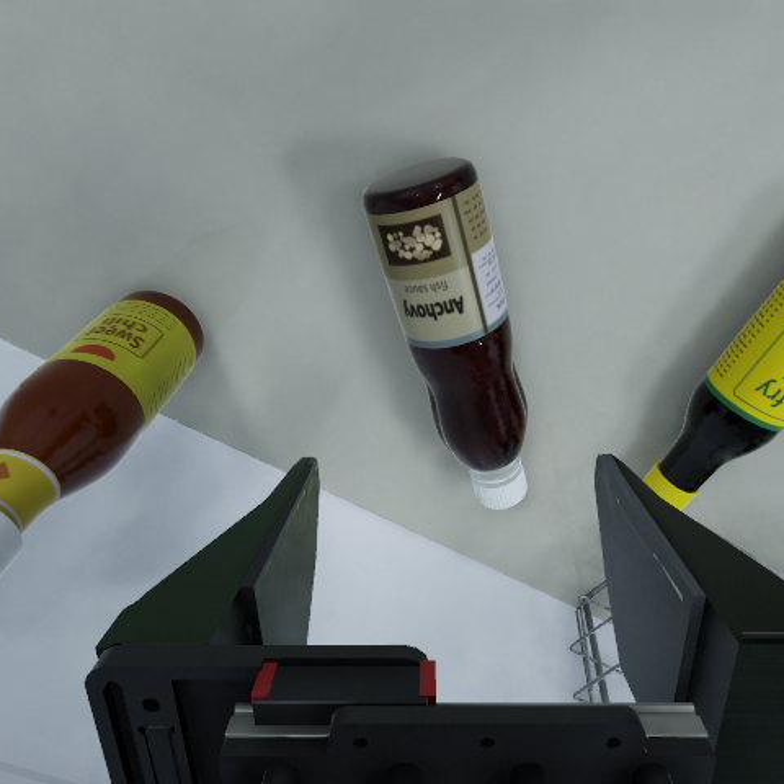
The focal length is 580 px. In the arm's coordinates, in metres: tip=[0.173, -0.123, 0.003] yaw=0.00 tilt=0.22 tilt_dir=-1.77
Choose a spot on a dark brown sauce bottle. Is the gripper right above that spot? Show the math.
Dark brown sauce bottle: at (458, 327)
Where the gripper would land: (459, 346)
Gap right in the picture ≈ -0.001 m
Gap up in the picture ≈ 0.010 m
Picture right, in the arm's axes = (cos(yaw), sin(yaw)) = (cos(0.00), sin(0.00)) = (1.000, 0.000)
Picture up, in the arm's axes = (-sin(yaw), cos(yaw)) = (0.000, 1.000)
Move = gap right × picture right + gap up × picture up = -0.001 × (1.000, 0.000) + 0.010 × (0.000, 1.000) = (-0.001, 0.010) m
New position = tip + move = (0.173, -0.123) + (-0.001, 0.010) = (0.172, -0.113) m
Length of the move = √((-0.001)² + 0.010²) = 0.010 m
Lined up (within 0.02 m)? 0.010 < 0.02, so yes
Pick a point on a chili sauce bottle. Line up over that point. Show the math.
Chili sauce bottle: at (92, 397)
Where the gripper would land: (459, 346)
Gap right in the picture ≈ -0.149 m
Gap up in the picture ≈ -0.002 m
Picture right, in the arm's axes = (cos(yaw), sin(yaw)) = (cos(0.00), sin(0.00)) = (1.000, 0.000)
Picture up, in the arm's axes = (-sin(yaw), cos(yaw)) = (0.000, 1.000)
Move = gap right × picture right + gap up × picture up = -0.149 × (1.000, 0.000) + (-0.002) × (0.000, 1.000) = (-0.149, -0.002) m
New position = tip + move = (0.173, -0.123) + (-0.149, -0.002) = (0.024, -0.125) m
Length of the move = √((-0.149)² + (-0.002)²) = 0.149 m
Already lined up (within 0.02 m)? 0.149 ≥ 0.02, so no
